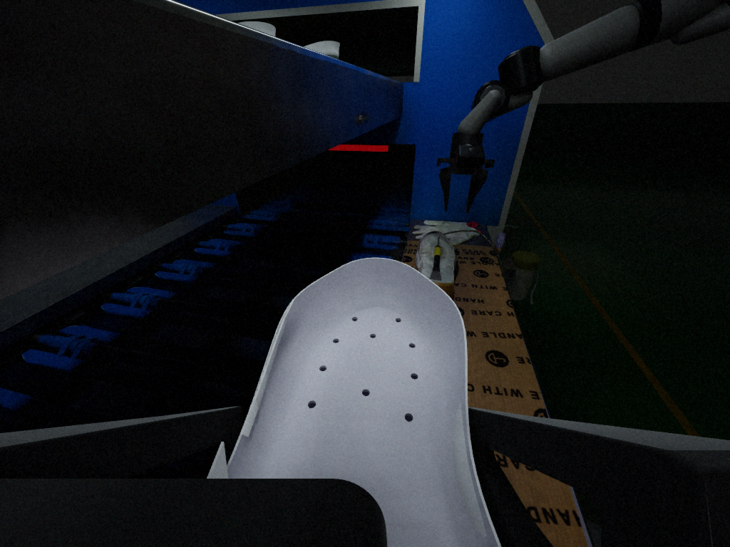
| the point at (47, 13) range from camera | 0.08 meters. |
| the point at (549, 487) range from camera | 0.29 meters. |
| the point at (19, 205) depth from viewpoint | 0.08 meters. |
| real distance the point at (549, 487) to the point at (492, 221) | 0.75 meters. |
